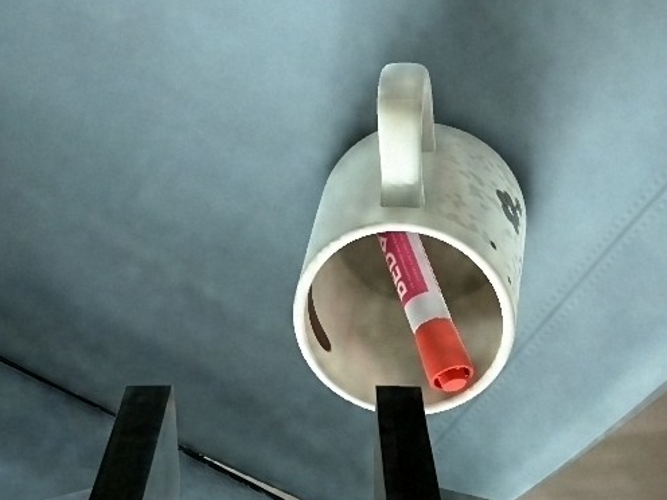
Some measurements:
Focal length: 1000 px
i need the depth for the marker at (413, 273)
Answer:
420 mm
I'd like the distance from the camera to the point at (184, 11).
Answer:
446 mm
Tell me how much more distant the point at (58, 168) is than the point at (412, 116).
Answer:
115 mm
